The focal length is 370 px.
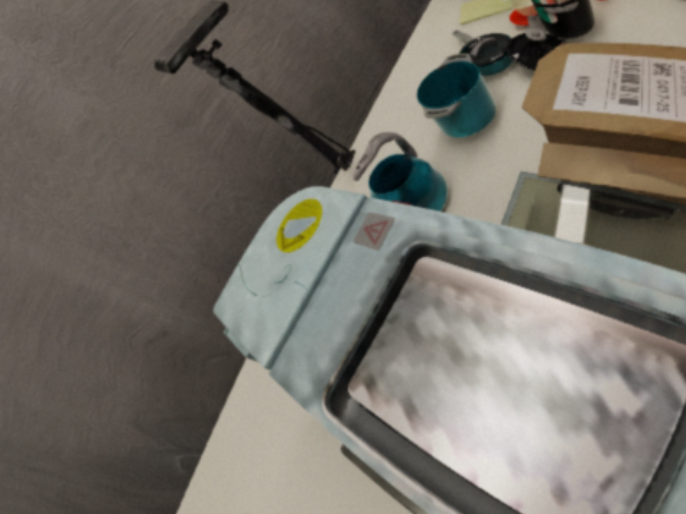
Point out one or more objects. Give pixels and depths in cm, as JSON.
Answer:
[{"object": "pale yellow rectangular slab", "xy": [494, 6], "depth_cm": 66.9}, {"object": "teal kettle", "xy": [418, 176], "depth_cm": 49.6}, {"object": "black pot", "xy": [578, 15], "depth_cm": 44.2}, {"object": "teal pot", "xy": [442, 98], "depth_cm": 59.8}]

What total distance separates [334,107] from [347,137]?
10.4 centimetres

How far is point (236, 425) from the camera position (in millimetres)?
587

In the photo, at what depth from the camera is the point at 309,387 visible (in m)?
0.26

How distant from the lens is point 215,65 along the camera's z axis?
546mm

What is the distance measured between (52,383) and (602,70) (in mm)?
1077

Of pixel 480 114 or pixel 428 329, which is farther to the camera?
pixel 480 114

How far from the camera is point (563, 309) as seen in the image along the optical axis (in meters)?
0.18

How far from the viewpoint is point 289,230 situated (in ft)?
1.20

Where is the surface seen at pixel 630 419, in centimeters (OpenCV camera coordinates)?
(14.2, 7.9, 12.9)

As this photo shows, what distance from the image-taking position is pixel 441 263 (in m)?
0.25

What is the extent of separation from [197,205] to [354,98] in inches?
23.05

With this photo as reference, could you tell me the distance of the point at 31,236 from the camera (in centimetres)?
53.5

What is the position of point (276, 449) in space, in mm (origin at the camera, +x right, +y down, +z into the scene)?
(-102, 299, 508)

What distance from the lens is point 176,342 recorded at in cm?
78.9

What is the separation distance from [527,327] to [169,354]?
2.658 feet

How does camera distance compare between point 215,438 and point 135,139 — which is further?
point 135,139

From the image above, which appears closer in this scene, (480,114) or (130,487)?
(480,114)
